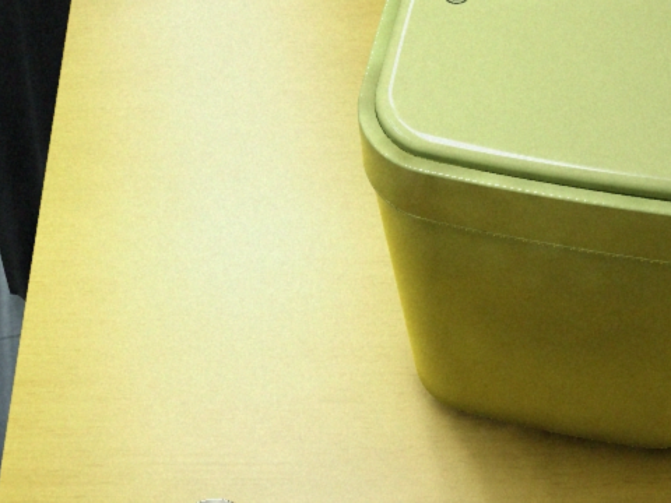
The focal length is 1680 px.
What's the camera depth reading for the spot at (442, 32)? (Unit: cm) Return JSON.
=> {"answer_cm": 85.4}
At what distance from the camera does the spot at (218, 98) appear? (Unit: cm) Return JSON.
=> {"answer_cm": 121.6}
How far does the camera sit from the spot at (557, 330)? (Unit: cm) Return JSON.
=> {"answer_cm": 93.0}
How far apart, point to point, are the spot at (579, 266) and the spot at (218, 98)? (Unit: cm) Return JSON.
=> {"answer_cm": 43.0}
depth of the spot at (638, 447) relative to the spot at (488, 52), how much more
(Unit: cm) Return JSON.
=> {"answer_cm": 20.0}
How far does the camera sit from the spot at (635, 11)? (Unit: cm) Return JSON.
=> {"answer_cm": 84.8}
